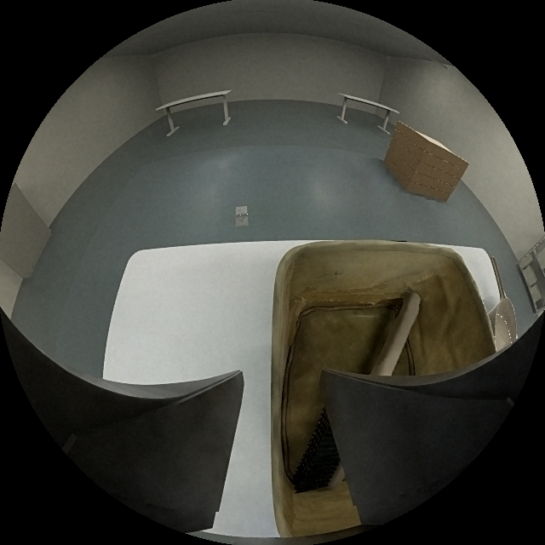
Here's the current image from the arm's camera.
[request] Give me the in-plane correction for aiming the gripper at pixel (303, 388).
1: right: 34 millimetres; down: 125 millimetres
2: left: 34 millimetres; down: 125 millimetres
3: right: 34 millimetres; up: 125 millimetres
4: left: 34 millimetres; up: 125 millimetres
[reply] 1
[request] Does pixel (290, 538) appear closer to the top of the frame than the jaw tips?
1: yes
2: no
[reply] 2
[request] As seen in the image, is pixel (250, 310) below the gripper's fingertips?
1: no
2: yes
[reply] 1
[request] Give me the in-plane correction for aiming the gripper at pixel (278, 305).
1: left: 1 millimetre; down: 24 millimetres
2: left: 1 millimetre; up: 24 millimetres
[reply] 2
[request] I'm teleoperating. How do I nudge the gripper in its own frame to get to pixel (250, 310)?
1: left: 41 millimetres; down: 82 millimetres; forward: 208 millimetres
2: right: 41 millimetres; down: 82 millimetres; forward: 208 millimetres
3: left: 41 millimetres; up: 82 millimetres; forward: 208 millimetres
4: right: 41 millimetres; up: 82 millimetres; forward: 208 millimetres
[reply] 1
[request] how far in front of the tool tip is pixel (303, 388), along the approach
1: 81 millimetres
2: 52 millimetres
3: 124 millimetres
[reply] 1
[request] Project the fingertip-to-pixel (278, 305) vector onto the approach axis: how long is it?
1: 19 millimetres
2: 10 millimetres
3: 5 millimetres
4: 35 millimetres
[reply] 4
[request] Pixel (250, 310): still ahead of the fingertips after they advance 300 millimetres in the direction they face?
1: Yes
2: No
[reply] 2
